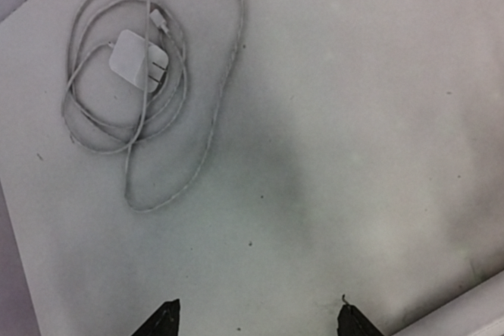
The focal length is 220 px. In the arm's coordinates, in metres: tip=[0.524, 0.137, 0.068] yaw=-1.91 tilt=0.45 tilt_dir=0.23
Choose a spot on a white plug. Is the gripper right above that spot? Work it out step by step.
White plug: at (133, 51)
Going straight down, the gripper lands at: (287, 237)
Gap right in the image ≈ -0.144 m
Gap up in the image ≈ 0.173 m
Image right, in the arm's axes = (cos(yaw), sin(yaw)) = (cos(-1.91), sin(-1.91)) = (-0.333, -0.943)
Image up, in the arm's axes = (-sin(yaw), cos(yaw)) = (0.943, -0.333)
Move = gap right * image right + gap up * image up = -0.144 * (-0.333, -0.943) + 0.173 * (0.943, -0.333) = (0.211, 0.078) m
New position = tip + move = (0.524, 0.137) + (0.211, 0.078) = (0.735, 0.215) m
Distance to move = sqrt(0.211^2 + 0.078^2) = 0.225 m
Lined up (within 0.02 m)? 0.225 >= 0.02, so no
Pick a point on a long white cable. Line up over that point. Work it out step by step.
Long white cable: at (83, 112)
Going straight down, the gripper lands at: (287, 237)
Gap right in the image ≈ -0.245 m
Gap up in the image ≈ 0.131 m
Image right, in the arm's axes = (cos(yaw), sin(yaw)) = (cos(-1.91), sin(-1.91)) = (-0.333, -0.943)
Image up, in the arm's axes = (-sin(yaw), cos(yaw)) = (0.943, -0.333)
Move = gap right * image right + gap up * image up = -0.245 * (-0.333, -0.943) + 0.131 * (0.943, -0.333) = (0.205, 0.187) m
New position = tip + move = (0.524, 0.137) + (0.205, 0.187) = (0.729, 0.324) m
Distance to move = sqrt(0.205^2 + 0.187^2) = 0.277 m
Lined up already (within 0.02 m)? 0.277 >= 0.02, so no
